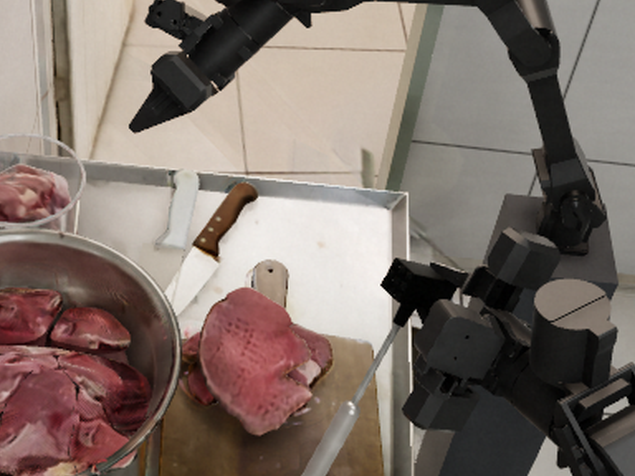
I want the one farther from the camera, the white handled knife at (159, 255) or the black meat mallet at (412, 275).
Of the white handled knife at (159, 255) and the black meat mallet at (412, 275), the one farther from the camera is the white handled knife.

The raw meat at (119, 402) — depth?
Seen from the camera, the raw meat at (119, 402) lies at a depth of 1.32 meters.

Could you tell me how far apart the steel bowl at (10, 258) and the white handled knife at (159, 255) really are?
The vector from the steel bowl at (10, 258) to the white handled knife at (159, 255) has a length of 0.19 meters.

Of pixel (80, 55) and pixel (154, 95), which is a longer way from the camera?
Depth comparison of pixel (80, 55) and pixel (154, 95): the farther is pixel (80, 55).

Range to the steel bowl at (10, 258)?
The camera is separated from the steel bowl at (10, 258) by 1.42 meters.

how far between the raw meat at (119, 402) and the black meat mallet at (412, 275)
The direct distance between the raw meat at (119, 402) and the black meat mallet at (412, 275) works out to 0.41 meters.

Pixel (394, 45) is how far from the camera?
From where the picture was taken, pixel (394, 45) is about 3.12 meters away.

